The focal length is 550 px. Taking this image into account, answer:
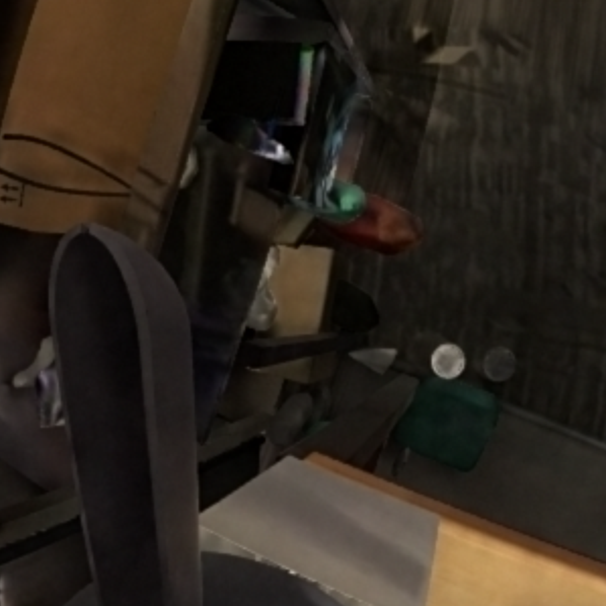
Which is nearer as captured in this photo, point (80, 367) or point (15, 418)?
point (80, 367)

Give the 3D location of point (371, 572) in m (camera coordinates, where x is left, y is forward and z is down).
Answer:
(-0.038, 0.239, 0.126)

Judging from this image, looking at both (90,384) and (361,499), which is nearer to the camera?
(90,384)

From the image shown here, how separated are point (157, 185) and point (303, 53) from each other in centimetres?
36.7

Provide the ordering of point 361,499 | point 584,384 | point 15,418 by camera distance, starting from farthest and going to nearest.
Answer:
point 584,384 → point 15,418 → point 361,499

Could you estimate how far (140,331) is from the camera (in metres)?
0.094

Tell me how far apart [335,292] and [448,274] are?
300 millimetres

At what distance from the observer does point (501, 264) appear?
4.290 ft

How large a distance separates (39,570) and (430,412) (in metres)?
0.928

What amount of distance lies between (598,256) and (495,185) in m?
0.312

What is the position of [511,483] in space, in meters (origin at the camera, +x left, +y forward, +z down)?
(-0.536, 1.262, 0.431)

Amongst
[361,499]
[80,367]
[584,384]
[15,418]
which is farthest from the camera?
[584,384]

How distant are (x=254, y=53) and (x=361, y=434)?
2.078 ft

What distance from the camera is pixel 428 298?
135.7cm

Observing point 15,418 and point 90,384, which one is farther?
point 15,418

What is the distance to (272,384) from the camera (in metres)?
1.420

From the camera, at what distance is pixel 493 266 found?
1.313 meters

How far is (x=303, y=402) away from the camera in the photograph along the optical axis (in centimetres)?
118.9

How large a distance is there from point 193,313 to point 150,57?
54.6 cm

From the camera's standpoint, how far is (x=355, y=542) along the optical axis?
0.268 metres

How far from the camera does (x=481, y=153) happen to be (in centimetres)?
133.3

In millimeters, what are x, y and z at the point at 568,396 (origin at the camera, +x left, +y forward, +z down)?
(-660, 1239, 213)

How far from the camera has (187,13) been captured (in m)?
0.684
